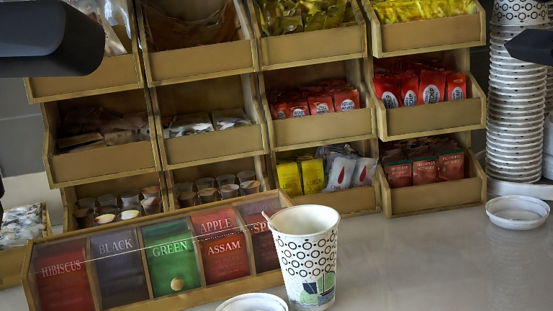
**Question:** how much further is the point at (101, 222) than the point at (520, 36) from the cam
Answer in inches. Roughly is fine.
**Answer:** ~6 in

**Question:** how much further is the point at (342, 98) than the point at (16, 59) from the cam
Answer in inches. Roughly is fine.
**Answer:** ~27 in

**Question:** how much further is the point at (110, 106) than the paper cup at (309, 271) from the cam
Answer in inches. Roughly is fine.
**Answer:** ~12 in

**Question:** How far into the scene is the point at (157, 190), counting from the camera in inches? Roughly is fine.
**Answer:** ~42 in

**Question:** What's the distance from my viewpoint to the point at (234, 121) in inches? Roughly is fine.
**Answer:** ~39 in

